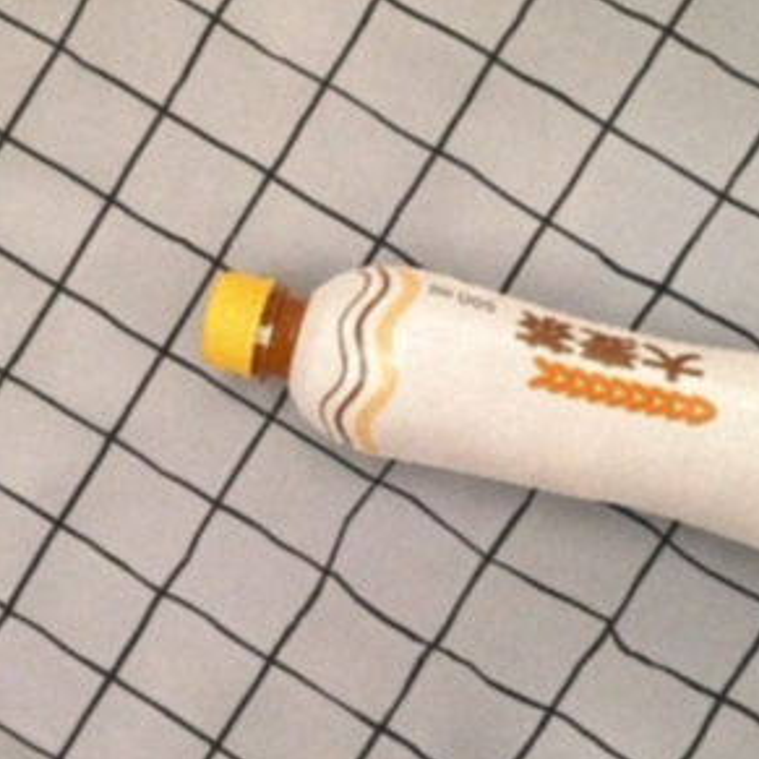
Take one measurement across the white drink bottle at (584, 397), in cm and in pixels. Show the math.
Physical size ≈ 5.5 cm
Edges: (563, 492), (601, 323)
Size in the image = √((601 − 563)² + (492 − 323)²) = 173 px
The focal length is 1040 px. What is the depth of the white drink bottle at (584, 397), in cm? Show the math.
Depth = focal length × physical size / size in the image = 1040 × 5.5 / 173 = 33.1 cm
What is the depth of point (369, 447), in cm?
34.1
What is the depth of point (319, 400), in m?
0.333
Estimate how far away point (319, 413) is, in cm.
33.7
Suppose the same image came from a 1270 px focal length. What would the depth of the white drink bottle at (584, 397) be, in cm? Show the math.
Depth = focal length × physical size / size in the image = 1270 × 5.5 / 173 = 40.4 cm
